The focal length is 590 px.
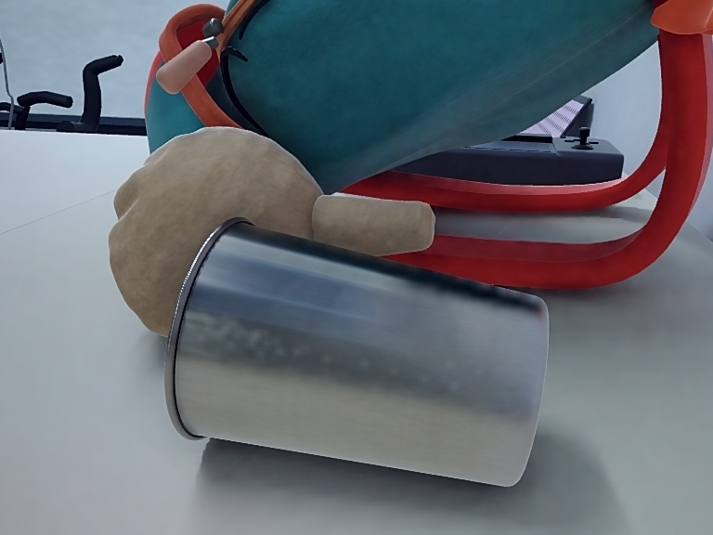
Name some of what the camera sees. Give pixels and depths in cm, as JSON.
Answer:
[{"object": "silver metal cup", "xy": [286, 348], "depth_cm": 13.1}]

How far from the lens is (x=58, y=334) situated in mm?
223

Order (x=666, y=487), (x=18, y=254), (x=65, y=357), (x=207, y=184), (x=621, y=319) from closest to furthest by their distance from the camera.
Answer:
(x=666, y=487), (x=207, y=184), (x=65, y=357), (x=621, y=319), (x=18, y=254)

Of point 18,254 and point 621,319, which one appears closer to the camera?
point 621,319

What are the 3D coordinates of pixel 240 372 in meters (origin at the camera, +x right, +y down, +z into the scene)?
(-0.026, 0.024, 0.133)

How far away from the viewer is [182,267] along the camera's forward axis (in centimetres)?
18.6

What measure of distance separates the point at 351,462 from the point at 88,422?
78 mm

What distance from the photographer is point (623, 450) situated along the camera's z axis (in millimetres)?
164

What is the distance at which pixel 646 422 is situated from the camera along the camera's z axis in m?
0.177

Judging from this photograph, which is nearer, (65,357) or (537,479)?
(537,479)

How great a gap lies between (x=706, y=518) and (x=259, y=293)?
118 millimetres

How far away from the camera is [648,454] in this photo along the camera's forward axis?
163mm

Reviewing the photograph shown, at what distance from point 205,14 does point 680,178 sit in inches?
7.88

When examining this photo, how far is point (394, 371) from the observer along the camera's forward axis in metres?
0.128

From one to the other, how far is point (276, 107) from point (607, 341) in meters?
0.154

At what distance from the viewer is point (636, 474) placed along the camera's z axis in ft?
0.509

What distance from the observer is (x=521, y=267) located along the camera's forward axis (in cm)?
27.0

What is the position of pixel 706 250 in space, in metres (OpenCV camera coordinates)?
(0.199, -0.010, 0.339)
